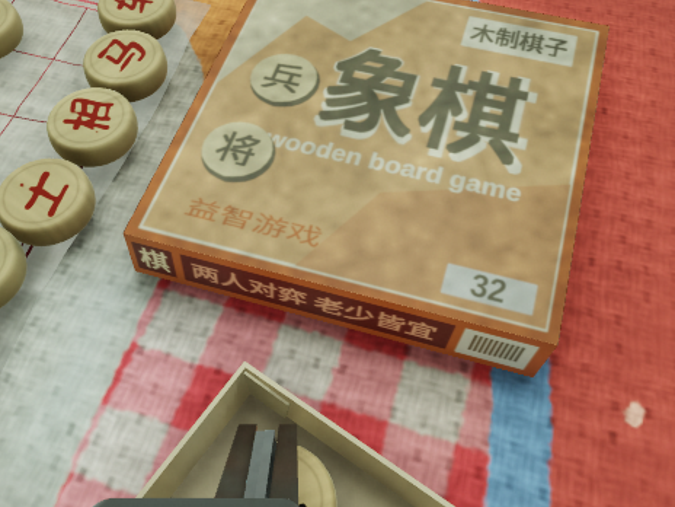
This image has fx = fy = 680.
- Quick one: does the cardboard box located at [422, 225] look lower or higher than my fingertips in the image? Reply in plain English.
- In the image, the cardboard box located at [422, 225] appears higher than the fingertips.
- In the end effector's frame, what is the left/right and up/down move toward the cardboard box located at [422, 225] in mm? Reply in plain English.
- It needs 40 millimetres to the right and 39 millimetres up.
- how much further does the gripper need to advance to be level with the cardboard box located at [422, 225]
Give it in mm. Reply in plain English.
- Approx. 51 millimetres.
